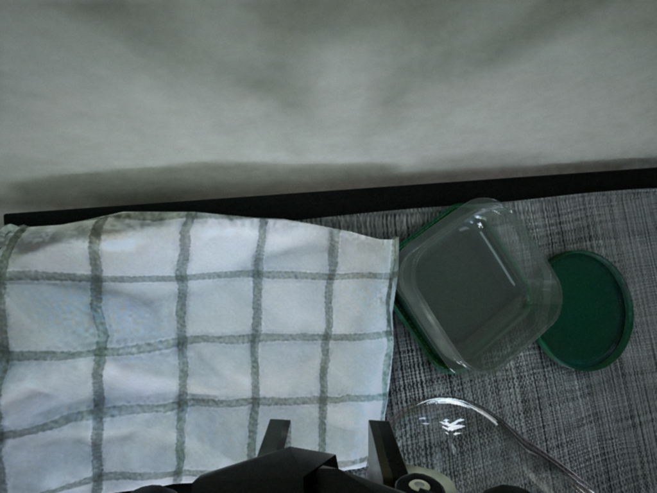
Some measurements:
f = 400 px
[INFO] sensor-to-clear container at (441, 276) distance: 263 mm
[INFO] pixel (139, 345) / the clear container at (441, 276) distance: 181 mm
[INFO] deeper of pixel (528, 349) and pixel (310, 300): pixel (528, 349)
